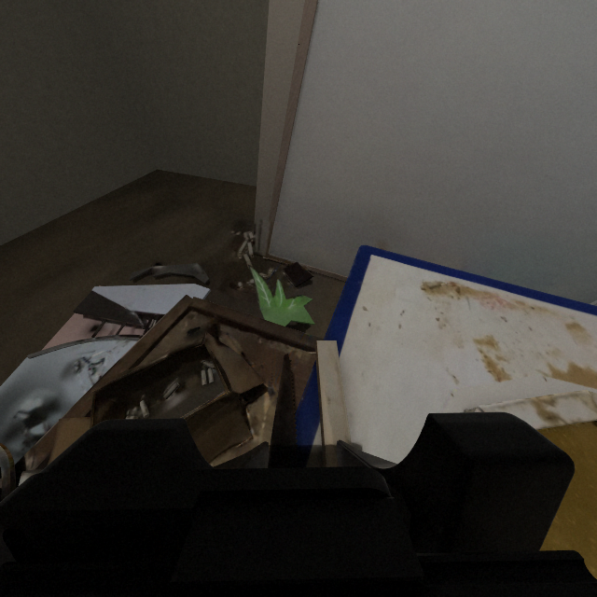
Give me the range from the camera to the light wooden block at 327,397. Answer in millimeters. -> ~223 millimeters
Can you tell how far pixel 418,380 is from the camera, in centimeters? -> ~26.1 centimeters
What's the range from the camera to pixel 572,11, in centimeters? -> ~41.2 centimeters
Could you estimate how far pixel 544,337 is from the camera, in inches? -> ~12.1 inches
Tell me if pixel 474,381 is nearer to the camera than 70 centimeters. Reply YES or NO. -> YES
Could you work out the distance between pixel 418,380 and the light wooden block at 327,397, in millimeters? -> ~129 millimeters
